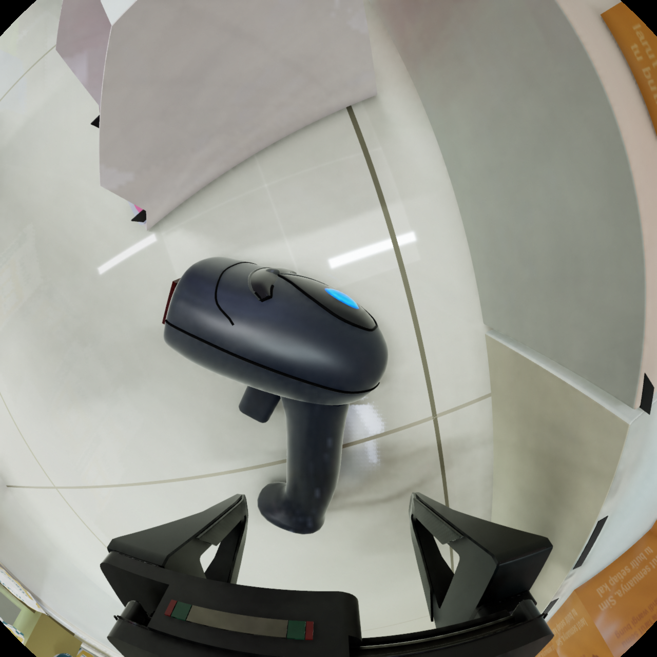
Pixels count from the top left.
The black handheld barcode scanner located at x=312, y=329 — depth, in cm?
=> Looks like 10.7 cm.
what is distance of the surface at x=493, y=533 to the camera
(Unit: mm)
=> That's 71 mm.
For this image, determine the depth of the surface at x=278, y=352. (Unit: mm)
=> 104 mm.
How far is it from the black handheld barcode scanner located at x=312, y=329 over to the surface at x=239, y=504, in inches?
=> It comes to 3.3 in.
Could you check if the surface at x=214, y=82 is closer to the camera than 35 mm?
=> no
